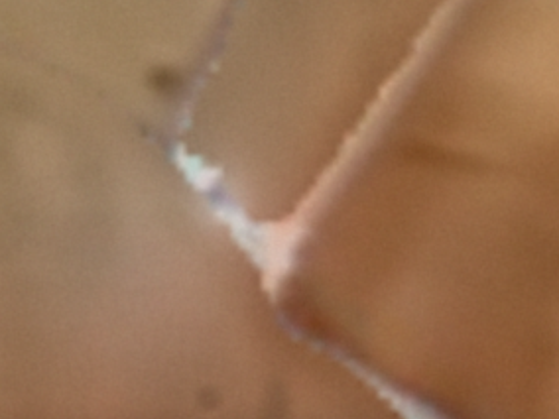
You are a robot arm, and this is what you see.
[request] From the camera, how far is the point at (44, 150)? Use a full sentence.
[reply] The range from the camera to the point at (44, 150) is 9.1 centimetres.
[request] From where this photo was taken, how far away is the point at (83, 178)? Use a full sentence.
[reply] The range from the camera to the point at (83, 178) is 9.1 centimetres.
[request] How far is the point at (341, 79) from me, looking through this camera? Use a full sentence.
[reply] Measured from the camera, the point at (341, 79) is 9.1 centimetres away.
